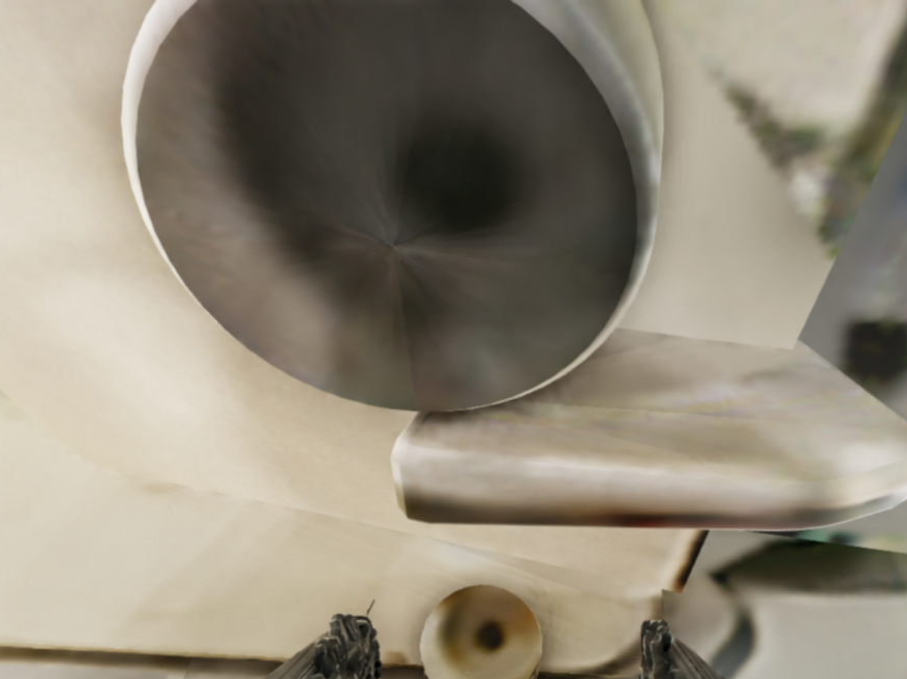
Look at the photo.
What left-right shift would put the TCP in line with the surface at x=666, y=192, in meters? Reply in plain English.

To line the gripper up with the surface at x=666, y=192, it needs to move 0.020 m to the right.

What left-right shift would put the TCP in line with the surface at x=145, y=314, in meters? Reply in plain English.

To line the gripper up with the surface at x=145, y=314, it needs to move 0.062 m to the left.

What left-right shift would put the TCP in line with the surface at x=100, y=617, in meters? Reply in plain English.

To line the gripper up with the surface at x=100, y=617, it needs to move 0.087 m to the left.

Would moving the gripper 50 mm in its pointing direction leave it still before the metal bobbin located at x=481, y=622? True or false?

False.

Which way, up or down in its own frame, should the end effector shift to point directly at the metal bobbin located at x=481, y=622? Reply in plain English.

To aim directly at the metal bobbin located at x=481, y=622, the end effector must shift, in its own frame, down.

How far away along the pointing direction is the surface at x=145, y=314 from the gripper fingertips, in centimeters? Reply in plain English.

The gripper's remaining advance to be level with the surface at x=145, y=314 is 2.7 cm.

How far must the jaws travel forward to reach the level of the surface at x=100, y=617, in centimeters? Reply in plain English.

The fingertips would come level with the surface at x=100, y=617 after a forward move of 2.8 cm.

